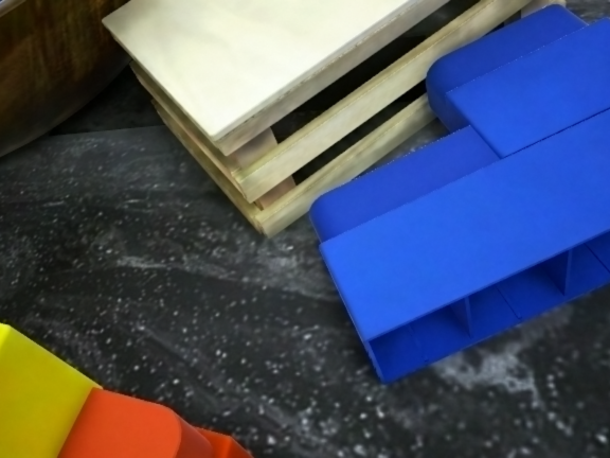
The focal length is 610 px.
How far away from the viewer does the short blue brick at 553,75 sit?
A: 0.393 metres
B: 0.208 metres
B

Depth to the blue toy brick at 441,246, please.
A: 0.261 metres
B: 0.180 metres
C: 0.124 metres
B

How far is the short blue brick at 553,75 away from the blue toy brick at 441,246?
A: 0.043 metres
B: 0.077 metres
B

